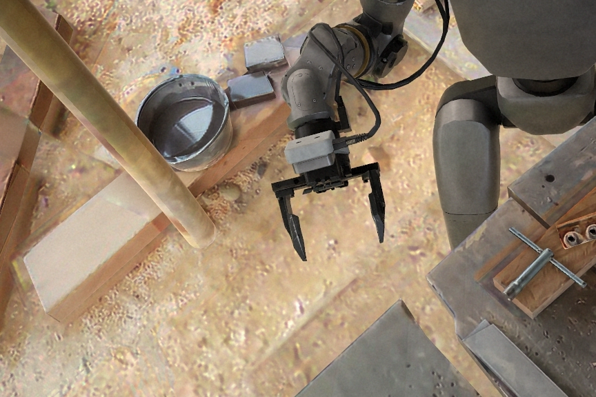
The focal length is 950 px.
Q: Quick check: width of the rectangular blocks at (255,89)? Reply in plain English.
A: Around 0.10 metres across.
Q: Compute the depth of the rectangular blocks at (255,89) in camera coordinates. Reply in plain English.
A: Approximately 2.16 metres.
Q: What's the depth of the rusty brown clamp plate in this frame? Reply in plain English.
A: Depth: 1.08 metres.
